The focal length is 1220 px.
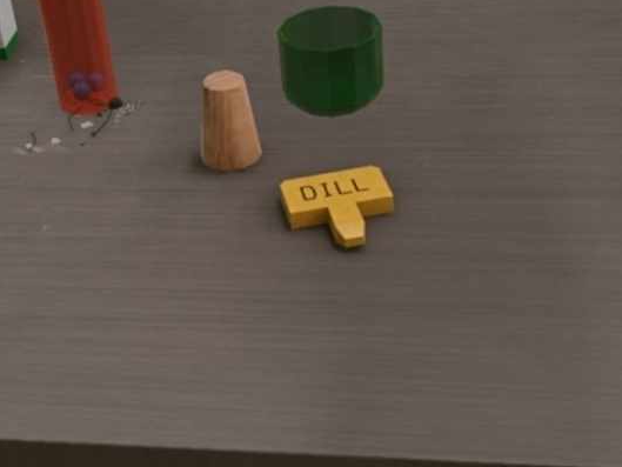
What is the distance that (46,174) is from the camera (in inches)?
26.57

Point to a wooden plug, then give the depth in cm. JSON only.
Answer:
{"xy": [221, 148], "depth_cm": 65.7}

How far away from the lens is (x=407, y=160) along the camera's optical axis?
66.2 centimetres

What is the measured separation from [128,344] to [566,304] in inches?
7.70

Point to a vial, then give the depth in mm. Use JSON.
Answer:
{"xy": [73, 13], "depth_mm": 688}

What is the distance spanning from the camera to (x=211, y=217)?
2.067 ft

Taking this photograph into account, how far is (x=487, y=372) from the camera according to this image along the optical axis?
0.524 m

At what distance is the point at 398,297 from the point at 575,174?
0.435 ft

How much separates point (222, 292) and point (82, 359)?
7.6 cm

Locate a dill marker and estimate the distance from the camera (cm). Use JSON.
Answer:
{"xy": [318, 194], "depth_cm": 62.2}

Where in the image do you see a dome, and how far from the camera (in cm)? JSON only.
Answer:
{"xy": [327, 66], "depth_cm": 67.7}

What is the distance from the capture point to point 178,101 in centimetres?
73.3

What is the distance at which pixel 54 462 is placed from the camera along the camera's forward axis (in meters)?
0.509

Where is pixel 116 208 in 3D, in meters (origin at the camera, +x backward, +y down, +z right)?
(-0.642, -0.013, -0.103)

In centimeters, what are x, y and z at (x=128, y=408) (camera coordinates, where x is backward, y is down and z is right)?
(-51.6, 7.5, -7.8)

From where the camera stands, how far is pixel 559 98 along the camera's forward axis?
0.705 meters

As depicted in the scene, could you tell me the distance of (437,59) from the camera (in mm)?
753
